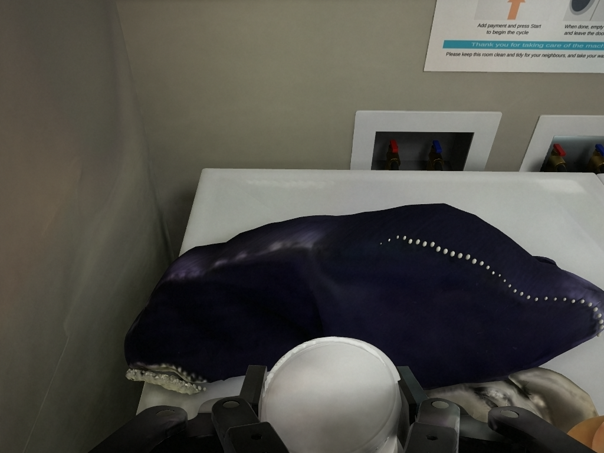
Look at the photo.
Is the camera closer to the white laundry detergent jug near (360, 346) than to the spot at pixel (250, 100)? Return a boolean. True
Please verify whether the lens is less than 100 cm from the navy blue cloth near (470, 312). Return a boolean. True
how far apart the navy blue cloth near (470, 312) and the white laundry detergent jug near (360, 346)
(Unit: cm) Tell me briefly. Straight line: 33.6 cm.
